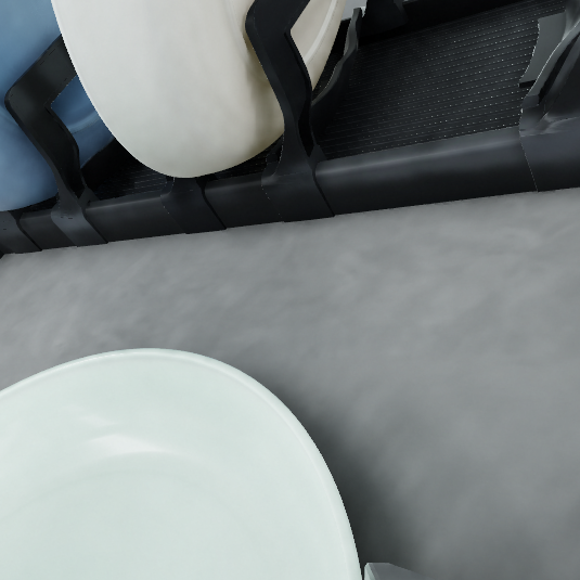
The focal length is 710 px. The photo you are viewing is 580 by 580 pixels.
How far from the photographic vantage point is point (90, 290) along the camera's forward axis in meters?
0.303

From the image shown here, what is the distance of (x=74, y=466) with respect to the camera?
21.7cm

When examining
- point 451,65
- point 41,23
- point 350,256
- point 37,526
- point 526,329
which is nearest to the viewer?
point 526,329

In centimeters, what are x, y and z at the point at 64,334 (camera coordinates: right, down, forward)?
(-9.2, 1.8, 28.7)

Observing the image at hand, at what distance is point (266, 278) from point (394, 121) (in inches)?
3.02

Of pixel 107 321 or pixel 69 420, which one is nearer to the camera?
pixel 69 420

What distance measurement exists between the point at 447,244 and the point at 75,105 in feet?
0.640

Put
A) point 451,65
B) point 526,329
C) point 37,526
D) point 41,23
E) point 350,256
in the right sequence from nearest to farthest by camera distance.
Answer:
point 526,329, point 37,526, point 350,256, point 451,65, point 41,23

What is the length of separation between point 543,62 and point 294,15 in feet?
0.269

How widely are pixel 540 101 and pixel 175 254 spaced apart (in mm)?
152

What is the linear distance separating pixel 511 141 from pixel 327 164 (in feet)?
0.207

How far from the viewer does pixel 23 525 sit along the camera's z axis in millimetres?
210

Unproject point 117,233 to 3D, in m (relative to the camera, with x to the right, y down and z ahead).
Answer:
(-0.077, -0.025, 0.317)

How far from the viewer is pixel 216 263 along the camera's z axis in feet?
0.885

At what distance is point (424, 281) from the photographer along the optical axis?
0.209 metres

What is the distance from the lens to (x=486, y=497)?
5.97 inches

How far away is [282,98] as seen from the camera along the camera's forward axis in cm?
22.6

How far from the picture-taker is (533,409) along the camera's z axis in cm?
16.1

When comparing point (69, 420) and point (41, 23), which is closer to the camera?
point (69, 420)

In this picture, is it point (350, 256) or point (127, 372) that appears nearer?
point (127, 372)

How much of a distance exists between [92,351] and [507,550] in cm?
17.6

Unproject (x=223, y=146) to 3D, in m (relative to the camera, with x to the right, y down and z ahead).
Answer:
(-0.022, -0.047, 0.235)

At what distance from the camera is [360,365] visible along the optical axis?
0.197 m
